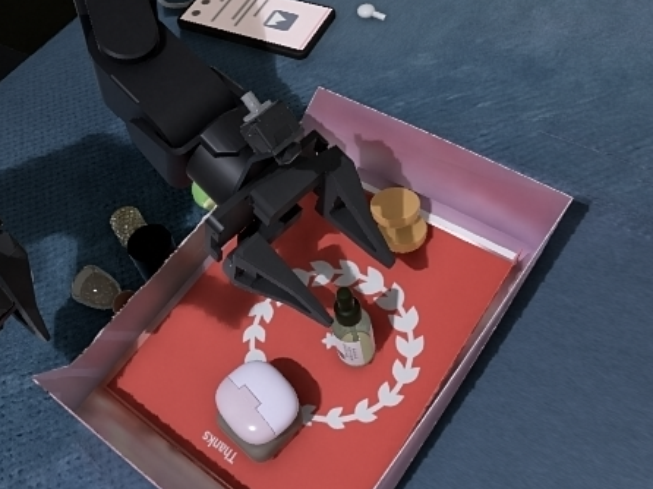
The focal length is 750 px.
### What is the distance between the camera and the phone located at x=299, y=28?
about 30 inches

### What's the as-the-crow-flies distance from the spot at x=385, y=264 to the spot at x=193, y=363?
about 6 inches

### Which is farther from the spot the photo was taken from, the white earbud case located at x=243, y=393 or the tan round lid located at x=388, y=215?
the tan round lid

### does the black cup located at x=160, y=243 sit closer to the lens than the small glass bottle located at x=353, y=344 does
Return a boolean.
false

### I'd like the distance from the camera to the speckled glass container located at x=103, y=293.
about 23 inches

### What's the 3D distance the black cup located at x=160, y=243 to the small glass bottle located at x=353, y=344?
about 8 inches

